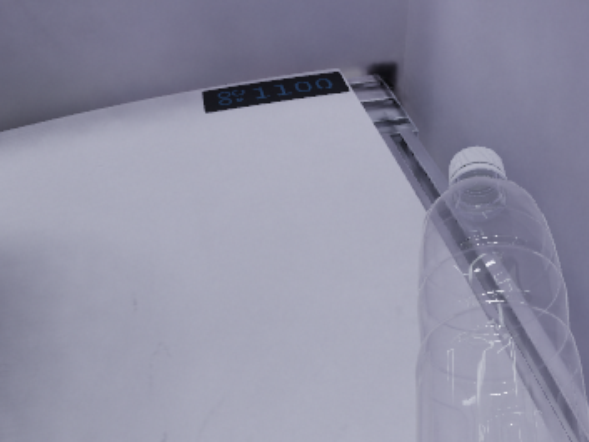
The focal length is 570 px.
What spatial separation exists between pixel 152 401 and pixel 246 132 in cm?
20.8

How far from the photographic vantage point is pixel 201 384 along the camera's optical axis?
0.248 meters

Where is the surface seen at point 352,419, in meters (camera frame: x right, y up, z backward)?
(0.024, -0.085, -0.231)

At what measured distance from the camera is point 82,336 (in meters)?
0.270

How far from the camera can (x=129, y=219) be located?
1.088 ft

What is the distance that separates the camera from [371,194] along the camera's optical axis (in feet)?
1.103

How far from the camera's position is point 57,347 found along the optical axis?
10.43 inches

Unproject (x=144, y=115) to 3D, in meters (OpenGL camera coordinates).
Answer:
(-0.114, 0.080, -0.416)

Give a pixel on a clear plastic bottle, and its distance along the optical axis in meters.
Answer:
(509, 292), 0.196 meters

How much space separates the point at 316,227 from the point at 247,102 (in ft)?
0.478

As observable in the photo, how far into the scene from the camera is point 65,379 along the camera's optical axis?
0.824ft

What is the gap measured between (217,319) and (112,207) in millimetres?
115

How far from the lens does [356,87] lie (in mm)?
465

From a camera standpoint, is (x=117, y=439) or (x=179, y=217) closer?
(x=117, y=439)

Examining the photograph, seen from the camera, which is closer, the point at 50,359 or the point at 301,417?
the point at 301,417

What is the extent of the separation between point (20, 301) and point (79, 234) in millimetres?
56

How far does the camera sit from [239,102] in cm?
42.1
